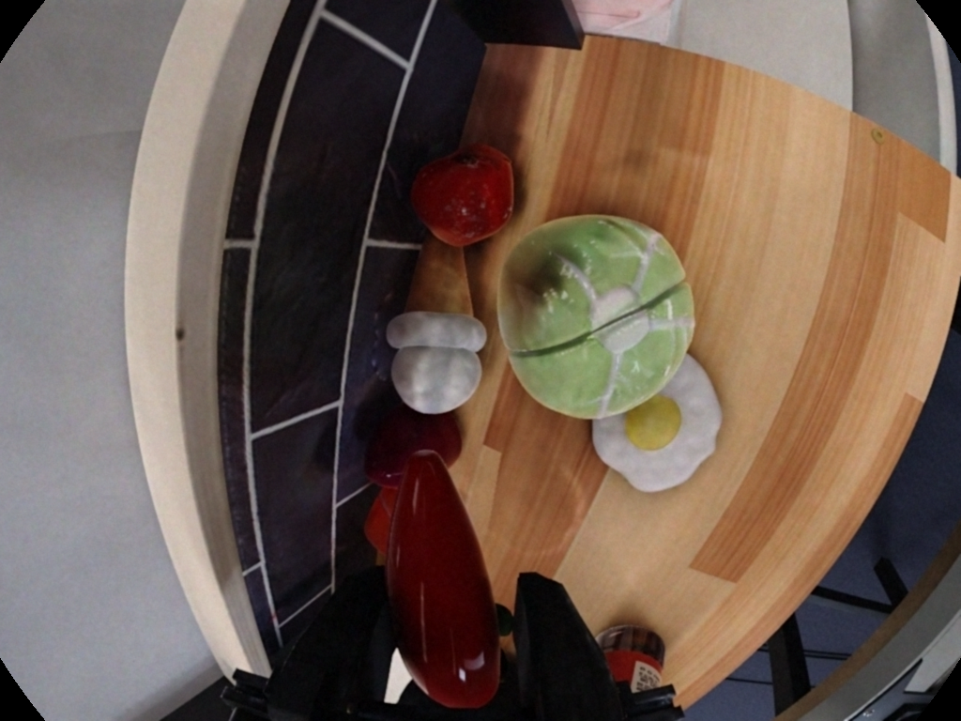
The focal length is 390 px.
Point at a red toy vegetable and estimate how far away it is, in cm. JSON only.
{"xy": [460, 201], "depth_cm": 12.5}
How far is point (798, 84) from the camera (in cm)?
17.2
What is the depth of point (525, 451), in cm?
17.5
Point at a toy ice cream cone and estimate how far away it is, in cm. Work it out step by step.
Position in the image: (433, 306)
Endpoints: (390, 321), (479, 321)
Apparent size = 479 − 390 = 89 px
Real size ≈ 3.4 cm
Distance = focal length × real size ÷ apparent size = 390 × 3.4 ÷ 89 = 14.9 cm
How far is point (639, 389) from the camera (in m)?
0.098
